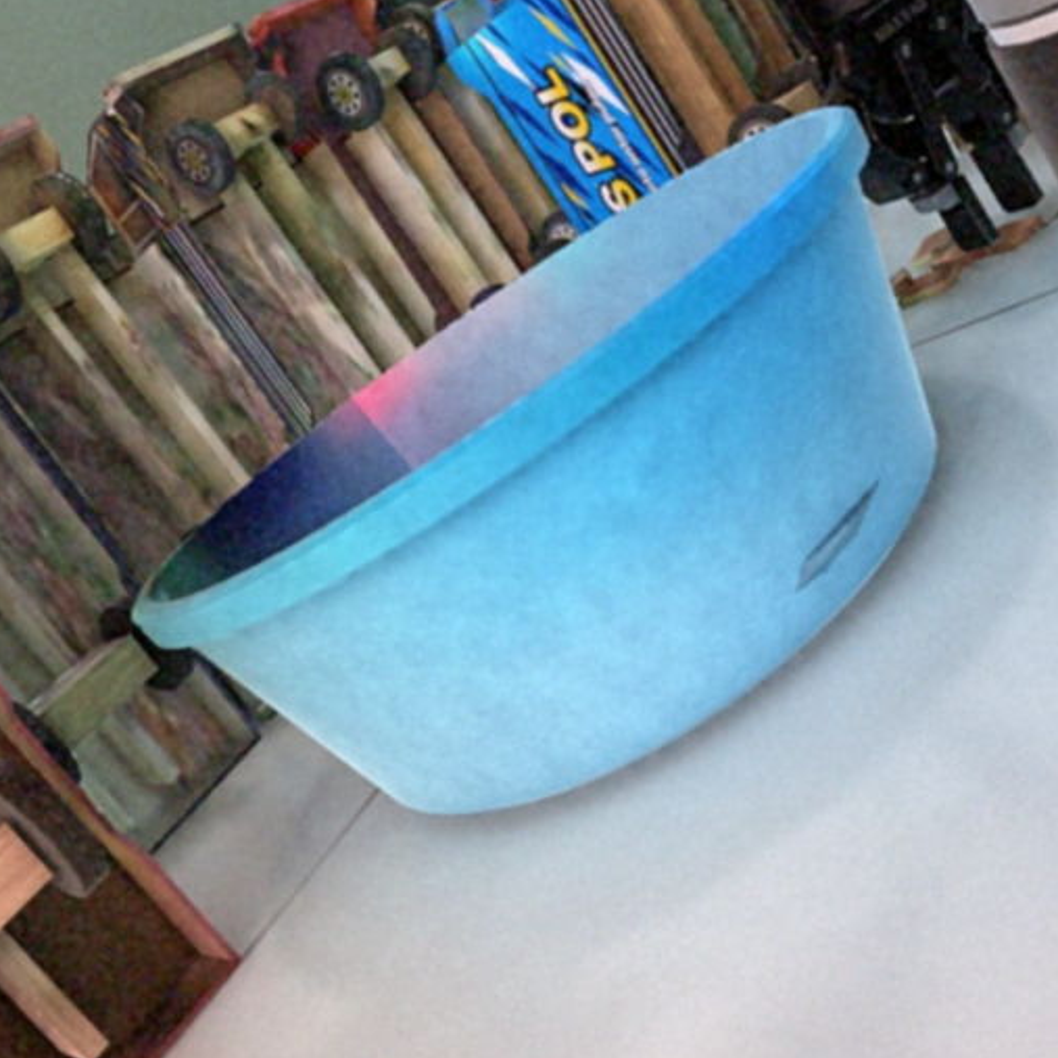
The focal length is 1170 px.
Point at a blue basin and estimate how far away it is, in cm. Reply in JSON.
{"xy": [489, 533], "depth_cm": 31.7}
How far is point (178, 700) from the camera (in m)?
0.636
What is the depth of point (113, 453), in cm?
66.4
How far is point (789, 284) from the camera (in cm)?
33.5
